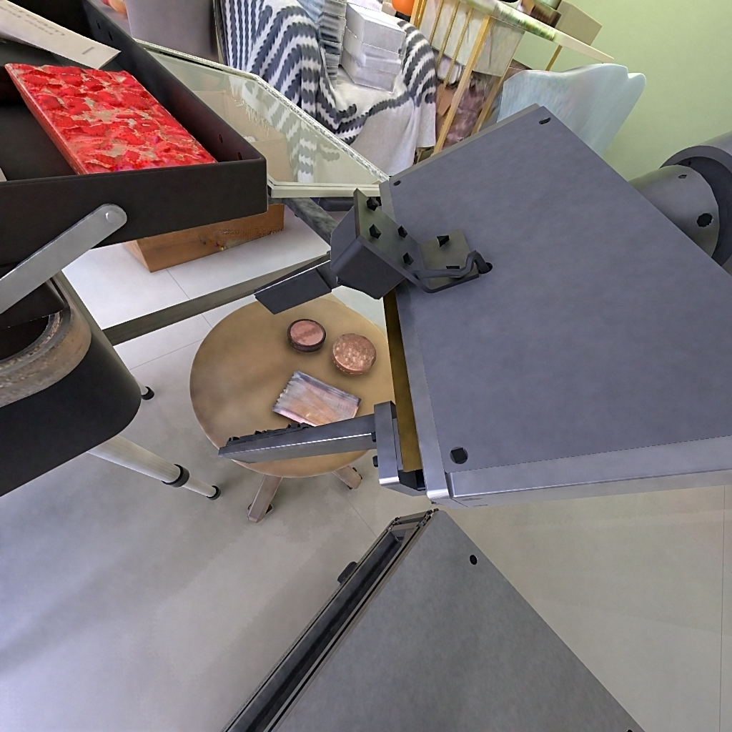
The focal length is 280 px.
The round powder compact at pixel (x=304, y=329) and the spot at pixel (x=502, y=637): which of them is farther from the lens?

The round powder compact at pixel (x=304, y=329)

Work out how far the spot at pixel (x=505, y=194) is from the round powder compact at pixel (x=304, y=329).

362 mm

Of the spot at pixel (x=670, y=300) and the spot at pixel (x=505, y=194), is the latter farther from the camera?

Yes

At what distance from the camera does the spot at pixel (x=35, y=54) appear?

175 mm

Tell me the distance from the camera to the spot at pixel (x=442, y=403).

82 mm

